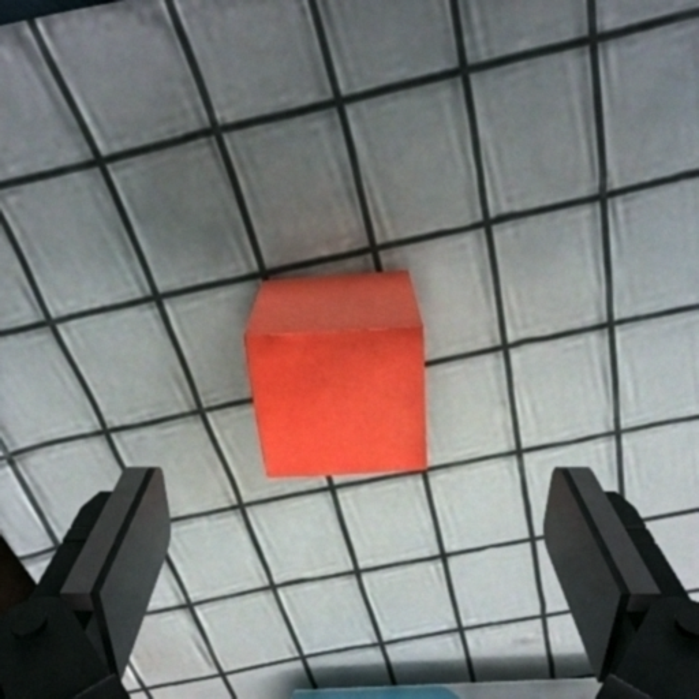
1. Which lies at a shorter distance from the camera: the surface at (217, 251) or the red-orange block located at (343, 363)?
The red-orange block located at (343, 363).
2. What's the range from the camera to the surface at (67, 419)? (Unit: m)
0.240m.
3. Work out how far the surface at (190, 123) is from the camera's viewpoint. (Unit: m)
0.194m.
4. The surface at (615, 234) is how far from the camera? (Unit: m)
0.212m.
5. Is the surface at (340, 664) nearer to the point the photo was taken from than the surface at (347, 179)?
No.
